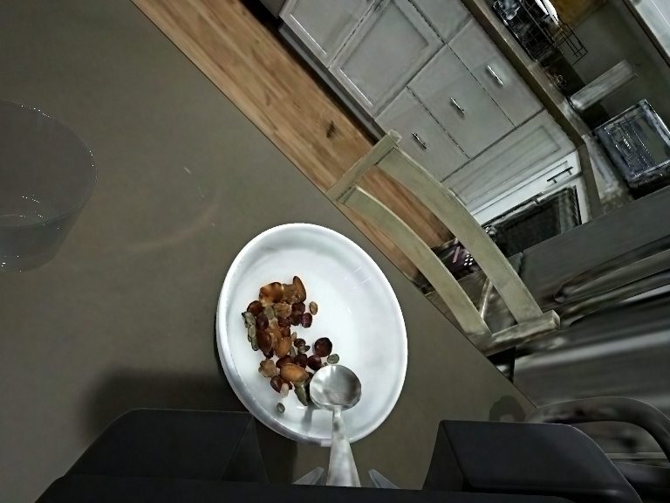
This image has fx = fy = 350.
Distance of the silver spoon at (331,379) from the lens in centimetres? Roughly 27.8 centimetres.
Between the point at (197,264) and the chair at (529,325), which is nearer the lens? Pretty sure it's the point at (197,264).
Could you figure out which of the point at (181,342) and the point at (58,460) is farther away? It's the point at (181,342).
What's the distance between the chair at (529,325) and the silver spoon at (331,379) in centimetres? Close to 48.5 centimetres.
